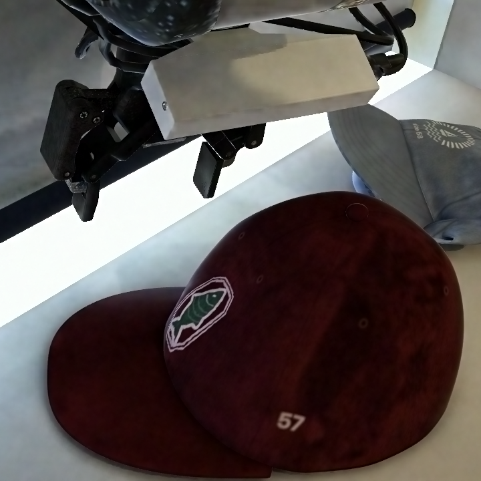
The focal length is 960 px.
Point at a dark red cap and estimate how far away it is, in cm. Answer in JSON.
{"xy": [346, 353], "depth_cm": 58.5}
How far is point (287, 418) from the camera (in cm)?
58.0
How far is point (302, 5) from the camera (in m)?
0.41
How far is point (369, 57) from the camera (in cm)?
55.1
